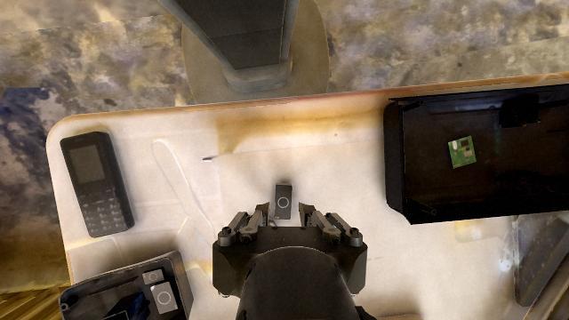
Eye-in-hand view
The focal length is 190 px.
| TCP correction for the point at (x=118, y=165) (millimeters) | 197 to the left and 46 up |
| side offset from the jaws to the point at (x=514, y=244) (millimeters) | 304 to the right |
| gap fingertips the point at (x=250, y=12) (millimeters) | 299 |
